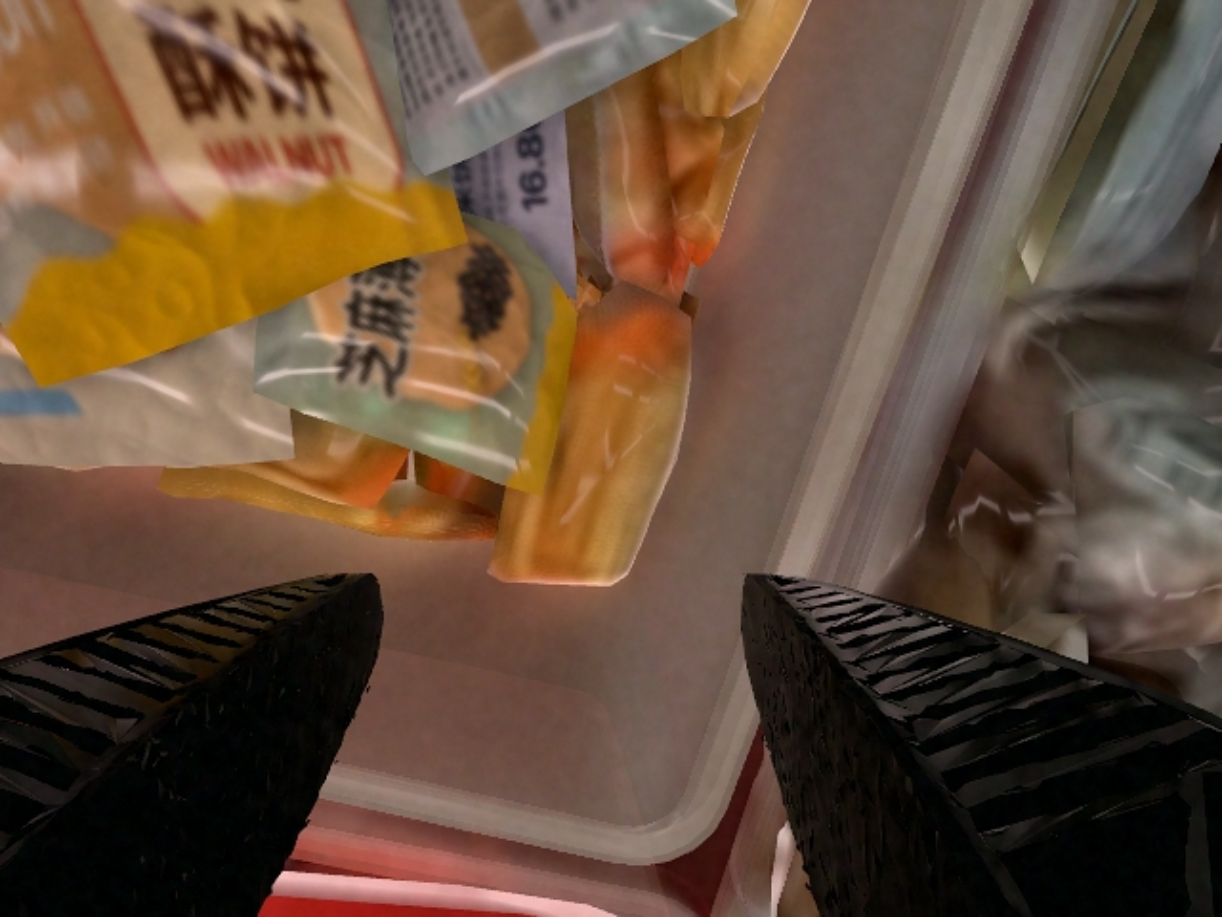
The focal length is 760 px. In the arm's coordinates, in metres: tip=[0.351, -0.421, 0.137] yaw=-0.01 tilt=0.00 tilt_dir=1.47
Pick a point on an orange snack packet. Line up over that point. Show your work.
Orange snack packet: pixel (577, 524)
Going straight down, the gripper lands at: (589, 396)
Error right in the picture: about -0.004 m
Error up in the picture: about -0.040 m
Picture right, in the arm's axes = (cos(yaw), sin(yaw)) = (cos(-0.01), sin(-0.01)) = (1.000, -0.010)
Picture up, in the arm's axes = (-sin(yaw), cos(yaw)) = (0.010, 1.000)
Move = error right * picture right + error up * picture up = -0.004 * (1.000, -0.010) + (-0.040) * (0.010, 1.000) = (-0.004, -0.040) m
Goal = tip + move = (0.351, -0.421) + (-0.004, -0.040) = (0.347, -0.461) m
Distance to move = sqrt((-0.004)^2 + (-0.040)^2) = 0.040 m
Lined up before the move (within 0.02 m)? 0.040 >= 0.02, so no
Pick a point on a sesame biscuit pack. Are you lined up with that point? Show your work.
Sesame biscuit pack: pixel (432, 331)
Going straight down, the gripper lands at: (589, 396)
Error right in the picture: about -0.042 m
Error up in the picture: about 0.021 m
Picture right, in the arm's axes = (cos(yaw), sin(yaw)) = (cos(-0.01), sin(-0.01)) = (1.000, -0.010)
Picture up, in the arm's axes = (-sin(yaw), cos(yaw)) = (0.010, 1.000)
Move = error right * picture right + error up * picture up = -0.042 * (1.000, -0.010) + 0.021 * (0.010, 1.000) = (-0.042, 0.021) m
Goal = tip + move = (0.351, -0.421) + (-0.042, 0.021) = (0.309, -0.400) m
Distance to move = sqrt((-0.042)^2 + 0.021^2) = 0.047 m
Lined up (within 0.02 m)? 0.047 >= 0.02, so no
